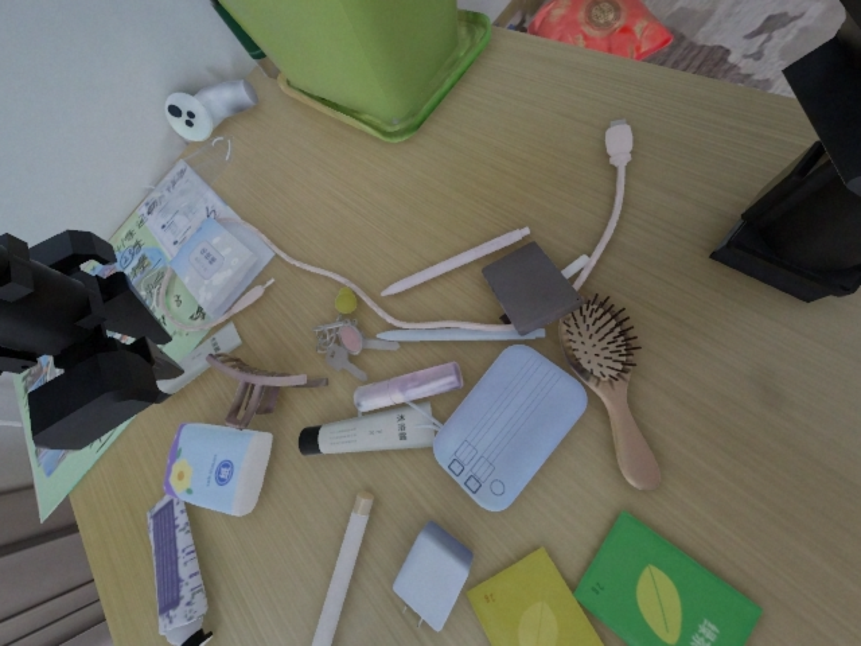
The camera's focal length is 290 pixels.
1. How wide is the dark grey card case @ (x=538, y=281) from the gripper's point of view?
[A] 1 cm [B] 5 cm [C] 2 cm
[B] 5 cm
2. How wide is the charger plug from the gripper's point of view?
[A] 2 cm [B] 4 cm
[B] 4 cm
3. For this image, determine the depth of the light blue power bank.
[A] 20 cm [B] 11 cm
[A] 20 cm
